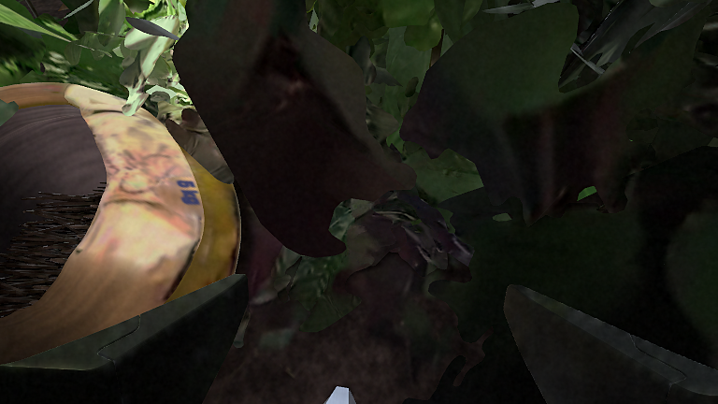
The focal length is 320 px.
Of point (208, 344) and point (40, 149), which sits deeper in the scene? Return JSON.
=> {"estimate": "point (40, 149)"}
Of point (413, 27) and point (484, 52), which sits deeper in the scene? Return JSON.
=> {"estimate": "point (413, 27)"}
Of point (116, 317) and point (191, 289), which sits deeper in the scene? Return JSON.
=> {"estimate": "point (191, 289)"}
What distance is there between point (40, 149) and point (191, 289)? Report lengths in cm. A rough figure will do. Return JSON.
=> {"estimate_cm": 42}
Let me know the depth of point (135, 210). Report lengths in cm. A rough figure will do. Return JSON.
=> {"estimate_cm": 33}
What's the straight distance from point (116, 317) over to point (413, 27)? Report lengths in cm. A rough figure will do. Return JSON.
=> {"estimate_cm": 36}
